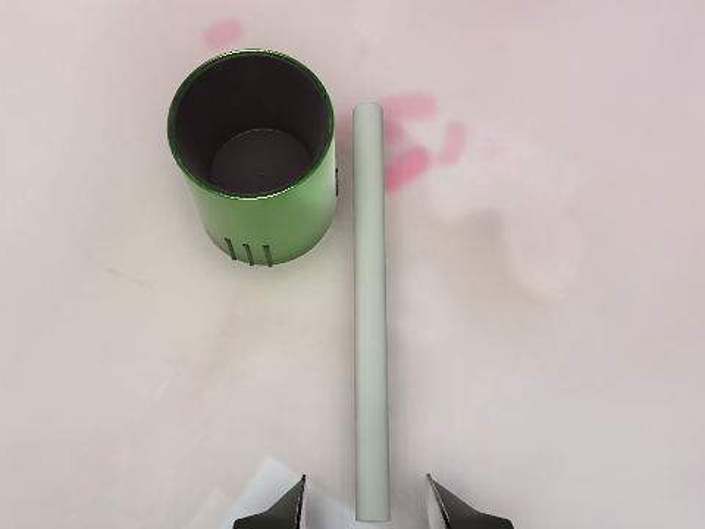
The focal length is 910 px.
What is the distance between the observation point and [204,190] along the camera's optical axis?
0.188 m

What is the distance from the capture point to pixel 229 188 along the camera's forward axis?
0.218 meters

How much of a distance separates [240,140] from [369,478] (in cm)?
8.6

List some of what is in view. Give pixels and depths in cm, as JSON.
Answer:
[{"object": "pale grey-green stick", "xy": [372, 174], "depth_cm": 22.9}, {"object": "green cylindrical container", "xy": [238, 112], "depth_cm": 21.5}]

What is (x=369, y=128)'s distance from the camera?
23.3 centimetres

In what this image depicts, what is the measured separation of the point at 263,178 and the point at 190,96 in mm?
30

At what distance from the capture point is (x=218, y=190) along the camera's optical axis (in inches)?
7.39

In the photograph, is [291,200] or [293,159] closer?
[291,200]

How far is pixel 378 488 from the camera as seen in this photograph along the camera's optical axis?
206 mm

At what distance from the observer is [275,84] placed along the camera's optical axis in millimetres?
206

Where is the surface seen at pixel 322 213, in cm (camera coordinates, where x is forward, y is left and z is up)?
(21.6, 0.7, 1.2)

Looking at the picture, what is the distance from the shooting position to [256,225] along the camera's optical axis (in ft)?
0.661

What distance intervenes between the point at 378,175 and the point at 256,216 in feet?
0.147

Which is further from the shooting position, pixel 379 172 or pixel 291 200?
pixel 379 172

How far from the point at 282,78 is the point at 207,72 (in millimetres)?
17

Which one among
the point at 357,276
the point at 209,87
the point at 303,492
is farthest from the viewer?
the point at 357,276

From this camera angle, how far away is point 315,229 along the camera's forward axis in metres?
0.220

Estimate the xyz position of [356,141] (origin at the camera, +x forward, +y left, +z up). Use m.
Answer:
(0.233, -0.001, 0.031)
